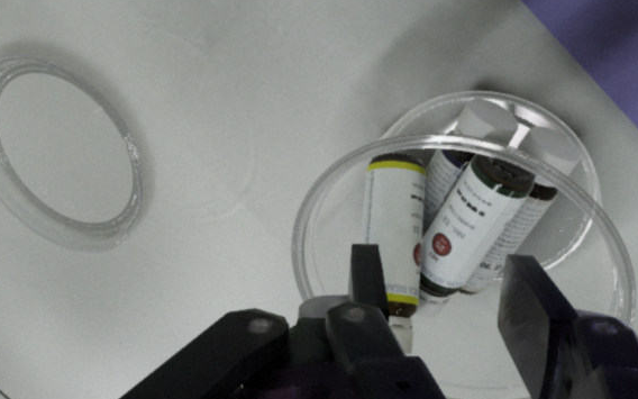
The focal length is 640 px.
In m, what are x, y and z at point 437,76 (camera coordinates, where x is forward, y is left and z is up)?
(0.260, -0.048, 0.050)

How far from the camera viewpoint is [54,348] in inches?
18.67

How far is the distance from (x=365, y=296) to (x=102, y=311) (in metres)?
0.33

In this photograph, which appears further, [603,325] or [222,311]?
[222,311]

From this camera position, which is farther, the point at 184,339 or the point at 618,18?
the point at 184,339

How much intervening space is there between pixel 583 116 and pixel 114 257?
28.2cm

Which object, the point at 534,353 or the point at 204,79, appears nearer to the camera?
the point at 534,353

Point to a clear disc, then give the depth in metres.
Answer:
(78, 186), 0.372 metres

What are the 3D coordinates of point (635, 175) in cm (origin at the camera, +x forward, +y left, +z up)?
(25.0, -12.4, 0.9)

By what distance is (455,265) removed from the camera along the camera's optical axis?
0.815ft

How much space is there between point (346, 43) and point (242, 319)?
175 mm

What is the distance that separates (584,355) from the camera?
11.3 cm

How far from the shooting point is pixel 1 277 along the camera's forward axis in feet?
1.49

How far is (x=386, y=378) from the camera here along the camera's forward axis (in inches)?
3.78

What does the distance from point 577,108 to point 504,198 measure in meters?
0.05

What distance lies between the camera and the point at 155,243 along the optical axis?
1.229 ft

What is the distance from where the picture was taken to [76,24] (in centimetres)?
31.7

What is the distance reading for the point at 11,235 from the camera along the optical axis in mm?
425
